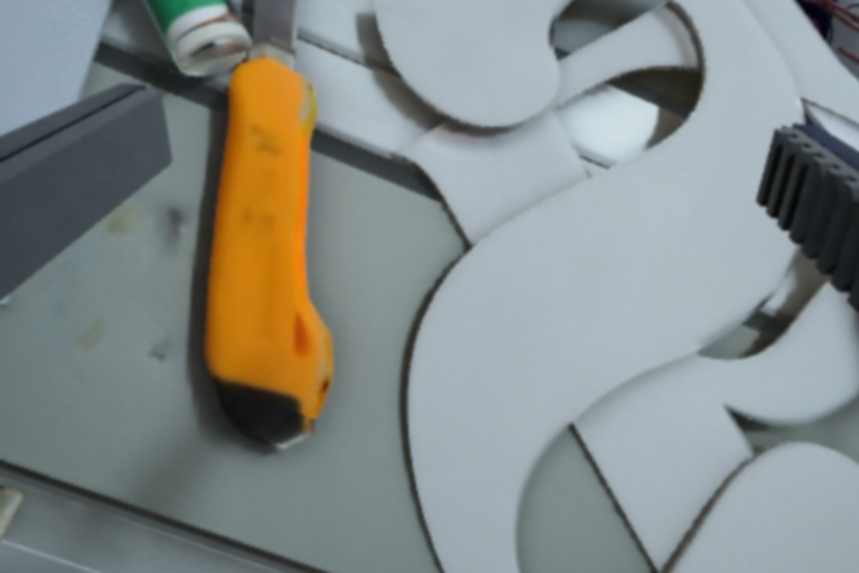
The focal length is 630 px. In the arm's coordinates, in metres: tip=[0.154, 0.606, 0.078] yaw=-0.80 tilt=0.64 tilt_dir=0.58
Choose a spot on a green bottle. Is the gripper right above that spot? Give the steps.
Green bottle: at (209, 34)
Spot straight below the gripper: (411, 254)
Gap right in the image ≈ -0.082 m
Gap up in the image ≈ 0.074 m
Image right, in the arm's axes = (cos(yaw), sin(yaw)) = (cos(-0.80), sin(-0.80)) = (0.697, -0.717)
Image up, in the arm's axes = (-sin(yaw), cos(yaw)) = (0.717, 0.697)
Move = gap right × image right + gap up × image up = -0.082 × (0.697, -0.717) + 0.074 × (0.717, 0.697) = (-0.004, 0.110) m
Target = tip + move = (0.154, 0.606) + (-0.004, 0.110) = (0.150, 0.716) m
Length of the move = √((-0.004)² + 0.110²) = 0.110 m
Lined up (within 0.02 m)? 0.110 ≥ 0.02, so no
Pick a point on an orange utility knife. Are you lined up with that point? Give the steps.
Orange utility knife: at (250, 248)
Spot straight below the gripper: (411, 254)
Gap right in the image ≈ -0.061 m
Gap up in the image ≈ -0.004 m
Image right, in the arm's axes = (cos(yaw), sin(yaw)) = (cos(-0.80), sin(-0.80)) = (0.697, -0.717)
Image up, in the arm's axes = (-sin(yaw), cos(yaw)) = (0.717, 0.697)
Move = gap right × image right + gap up × image up = -0.061 × (0.697, -0.717) + (-0.004) × (0.717, 0.697) = (-0.045, 0.041) m
Target = tip + move = (0.154, 0.606) + (-0.045, 0.041) = (0.109, 0.647) m
Length of the move = √((-0.045)² + 0.041²) = 0.061 m
Lined up (within 0.02 m)? 0.061 ≥ 0.02, so no
